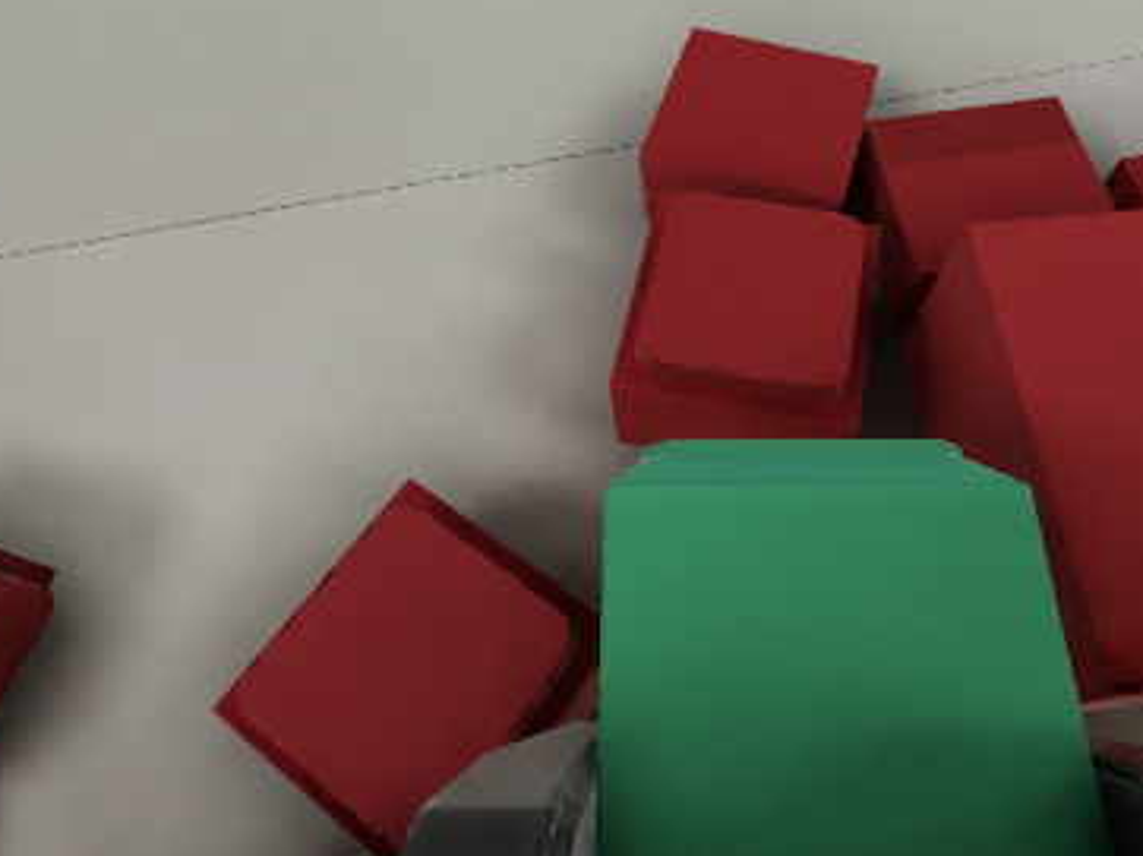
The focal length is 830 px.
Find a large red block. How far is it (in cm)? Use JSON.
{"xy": [1037, 383], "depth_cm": 9.0}
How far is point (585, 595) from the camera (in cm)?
11.2
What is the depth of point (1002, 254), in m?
0.097
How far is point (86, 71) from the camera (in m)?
0.159
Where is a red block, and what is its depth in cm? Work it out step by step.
Pixel: (775, 355)
Edge pixels: (628, 315), (868, 340)
Size in pixels = √((868 - 628)² + (340 - 315)²) = 241 px
Actual size ≈ 3.1 cm
Distance = focal length × actual size / size in pixels = 830 × 3.1 / 241 = 10.7 cm
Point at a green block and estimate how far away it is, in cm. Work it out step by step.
Pixel: (835, 762)
Edge pixels: (596, 810), (1101, 810)
Size in pixels = 1101 - 596 = 505 px
Actual size ≈ 3.1 cm
Distance = focal length × actual size / size in pixels = 830 × 3.1 / 505 = 5.1 cm
